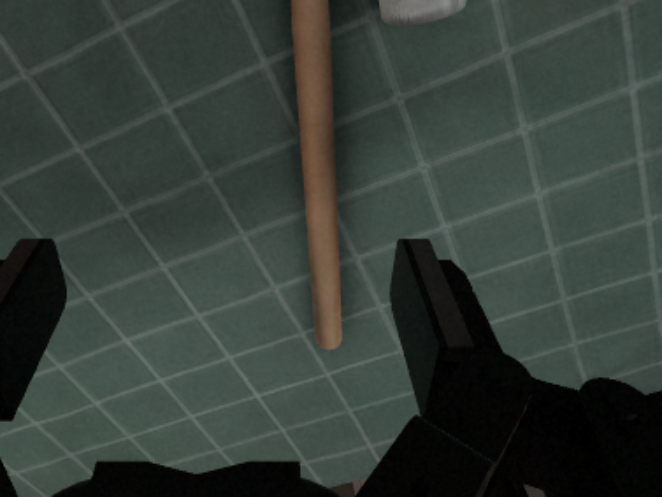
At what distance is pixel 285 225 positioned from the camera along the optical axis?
0.279 m

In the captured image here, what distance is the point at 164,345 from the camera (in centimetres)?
32.3

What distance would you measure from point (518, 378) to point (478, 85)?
0.577ft

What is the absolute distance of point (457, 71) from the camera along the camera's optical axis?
0.783ft

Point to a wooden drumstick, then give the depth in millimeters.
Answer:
(313,64), 213 millimeters

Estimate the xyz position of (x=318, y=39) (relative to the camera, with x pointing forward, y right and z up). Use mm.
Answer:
(207, -5, 83)

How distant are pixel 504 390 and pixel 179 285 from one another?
0.228 m

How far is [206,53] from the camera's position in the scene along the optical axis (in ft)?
0.724

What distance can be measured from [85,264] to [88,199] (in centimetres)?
4.2

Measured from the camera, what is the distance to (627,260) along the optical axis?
0.317 m

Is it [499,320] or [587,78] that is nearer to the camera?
[587,78]

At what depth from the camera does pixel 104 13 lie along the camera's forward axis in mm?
206

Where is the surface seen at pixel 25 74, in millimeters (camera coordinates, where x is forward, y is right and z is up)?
(216, -134, 76)

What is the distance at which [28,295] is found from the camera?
0.376 feet

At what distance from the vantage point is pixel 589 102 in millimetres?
255

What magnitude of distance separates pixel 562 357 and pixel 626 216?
105 millimetres
